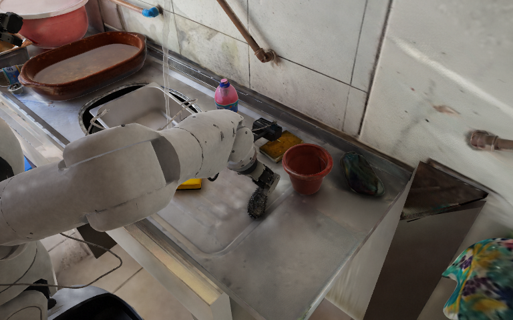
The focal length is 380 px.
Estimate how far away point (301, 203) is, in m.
0.974
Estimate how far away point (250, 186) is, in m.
1.032
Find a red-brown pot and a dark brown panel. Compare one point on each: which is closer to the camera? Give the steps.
Red-brown pot: pixel (304, 172), depth ≈ 103.9 cm
Dark brown panel: pixel (445, 206), depth ≈ 92.7 cm
Depths: 92.7 < 103.9
Answer: dark brown panel
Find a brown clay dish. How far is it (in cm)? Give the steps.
Position in the image: (51, 75)
Edges: (25, 86), (146, 45)
Size in pixels = √((146 - 25)² + (86 - 45)²) = 128 px
True size ≈ 44.7 cm
Distance from the camera = focal length × true size / size in pixels = 380 × 44.7 / 128 = 132.7 cm
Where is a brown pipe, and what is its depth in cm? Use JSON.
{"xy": [160, 9], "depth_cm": 138.2}
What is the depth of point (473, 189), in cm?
90.2
